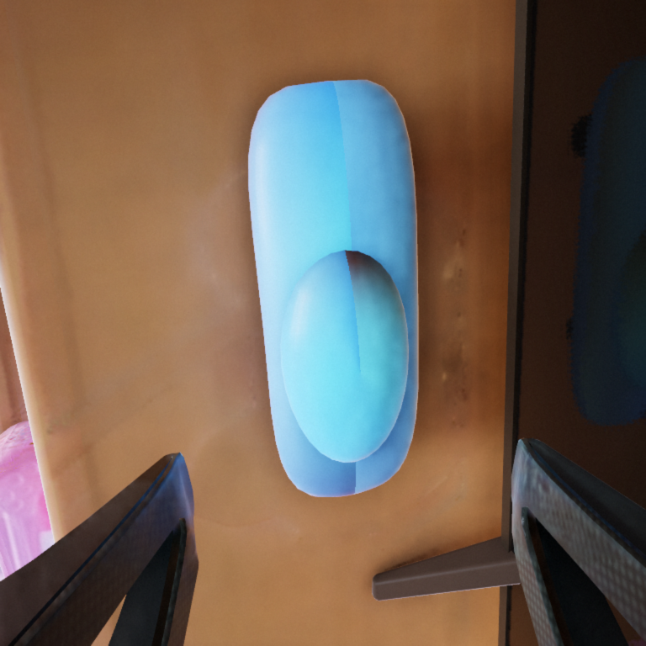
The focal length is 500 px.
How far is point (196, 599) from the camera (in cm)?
20.0
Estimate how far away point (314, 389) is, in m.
0.141
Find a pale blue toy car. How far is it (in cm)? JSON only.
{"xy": [317, 178], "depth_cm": 12.7}
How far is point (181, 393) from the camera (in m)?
0.171
